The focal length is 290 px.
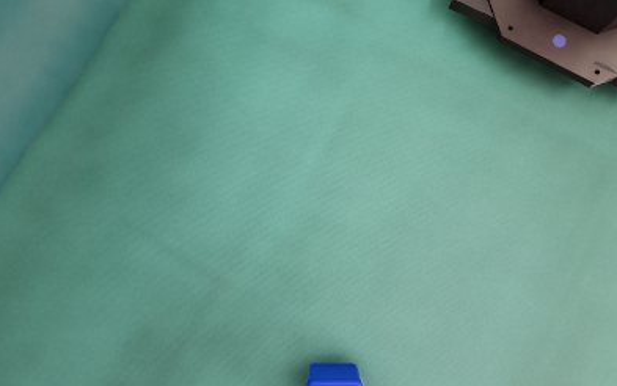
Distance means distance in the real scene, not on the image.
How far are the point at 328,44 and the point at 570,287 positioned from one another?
0.305m

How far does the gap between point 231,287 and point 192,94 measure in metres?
0.182

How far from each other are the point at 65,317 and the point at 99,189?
0.116 meters

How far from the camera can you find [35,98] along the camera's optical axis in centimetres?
28.2

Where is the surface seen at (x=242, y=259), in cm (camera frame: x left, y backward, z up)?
(5.7, -25.1, -6.4)

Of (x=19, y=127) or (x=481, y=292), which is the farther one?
(x=19, y=127)

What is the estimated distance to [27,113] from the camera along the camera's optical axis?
28.1cm

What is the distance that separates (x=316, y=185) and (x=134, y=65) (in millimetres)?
207

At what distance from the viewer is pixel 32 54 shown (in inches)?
10.83

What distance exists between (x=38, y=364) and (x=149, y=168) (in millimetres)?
193

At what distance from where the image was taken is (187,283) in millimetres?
249

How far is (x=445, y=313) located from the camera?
0.230m

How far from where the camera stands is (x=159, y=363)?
9.14 inches

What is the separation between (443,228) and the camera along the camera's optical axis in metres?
0.249

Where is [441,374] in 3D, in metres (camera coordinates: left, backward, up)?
(-0.112, -0.217, -0.155)

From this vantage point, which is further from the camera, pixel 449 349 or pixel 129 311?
pixel 129 311

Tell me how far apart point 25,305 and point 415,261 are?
0.342m

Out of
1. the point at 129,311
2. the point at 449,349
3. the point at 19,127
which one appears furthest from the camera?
the point at 19,127

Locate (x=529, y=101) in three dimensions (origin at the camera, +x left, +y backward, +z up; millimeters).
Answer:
(-202, -275, 77)

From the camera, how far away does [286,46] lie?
302 mm

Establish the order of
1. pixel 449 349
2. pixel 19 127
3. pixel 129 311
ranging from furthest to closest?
pixel 19 127
pixel 129 311
pixel 449 349

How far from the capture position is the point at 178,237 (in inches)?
10.23

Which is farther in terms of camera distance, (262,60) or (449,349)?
(262,60)
